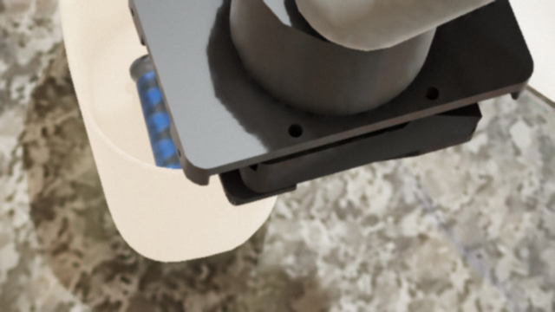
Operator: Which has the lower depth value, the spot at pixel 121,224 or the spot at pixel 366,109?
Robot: That would be the spot at pixel 366,109.
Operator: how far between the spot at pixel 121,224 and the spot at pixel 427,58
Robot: About 8.7 inches, straight-line.
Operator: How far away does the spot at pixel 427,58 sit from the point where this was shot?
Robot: The depth is 21.6 inches.
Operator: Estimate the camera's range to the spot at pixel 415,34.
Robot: Close to 19.2 inches.
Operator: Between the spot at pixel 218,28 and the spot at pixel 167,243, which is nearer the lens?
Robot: Should be the spot at pixel 218,28.
